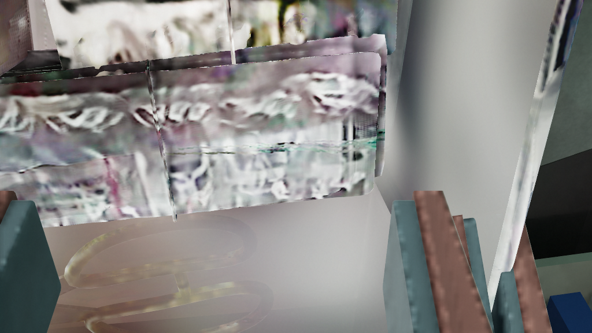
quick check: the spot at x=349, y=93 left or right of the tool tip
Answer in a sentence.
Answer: Horizontally, the spot at x=349, y=93 is offset from the gripper to the right.
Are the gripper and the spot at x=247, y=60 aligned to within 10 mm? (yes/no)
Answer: No.
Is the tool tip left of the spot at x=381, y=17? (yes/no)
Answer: Yes.
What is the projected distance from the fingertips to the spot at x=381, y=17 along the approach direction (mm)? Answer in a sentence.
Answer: For the fingertips to be even with the spot at x=381, y=17, the arm must advance 95 mm.
